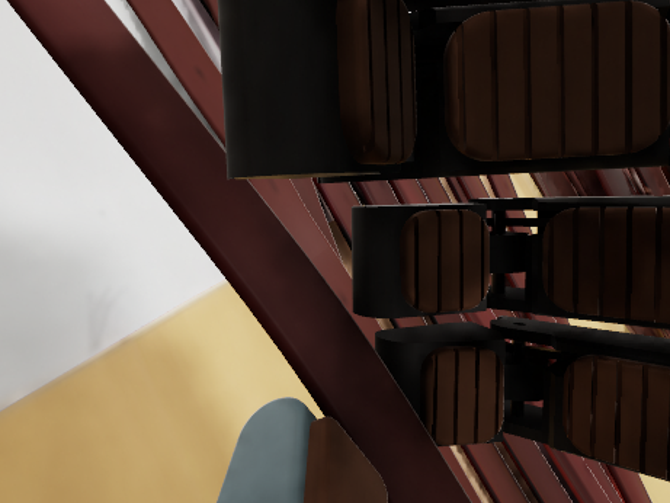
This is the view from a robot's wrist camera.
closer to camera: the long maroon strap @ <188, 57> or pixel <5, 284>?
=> Pixel <5, 284> is the nearer one.
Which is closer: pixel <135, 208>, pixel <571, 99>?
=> That's pixel <571, 99>.
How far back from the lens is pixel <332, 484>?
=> 72 mm or so.
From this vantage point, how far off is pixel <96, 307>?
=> It's about 160 mm away.
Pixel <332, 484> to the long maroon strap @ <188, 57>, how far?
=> About 168 mm apart.
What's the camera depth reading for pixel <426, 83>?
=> Somewhere near 69 mm.
